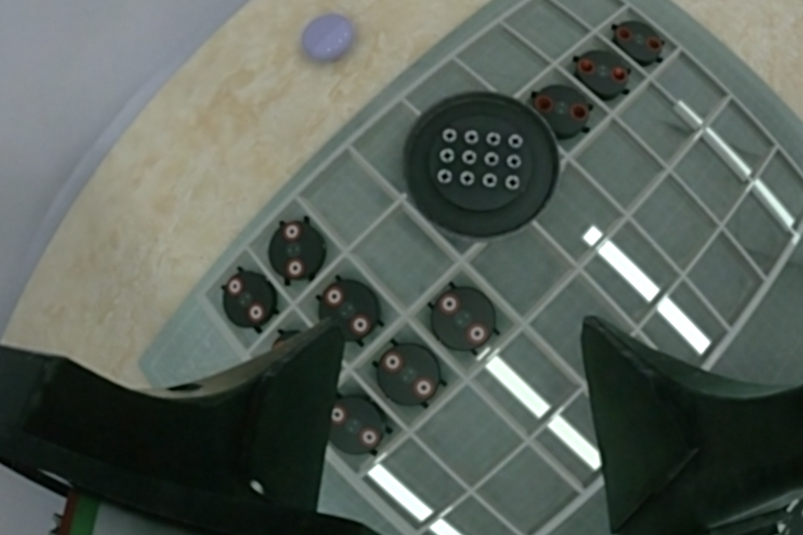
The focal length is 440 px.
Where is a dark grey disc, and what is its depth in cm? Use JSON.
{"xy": [409, 378], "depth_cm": 29.4}
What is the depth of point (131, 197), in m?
0.35
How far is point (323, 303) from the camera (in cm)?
30.5
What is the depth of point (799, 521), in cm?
27.1
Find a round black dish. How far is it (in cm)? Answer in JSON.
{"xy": [555, 161], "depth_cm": 29.5}
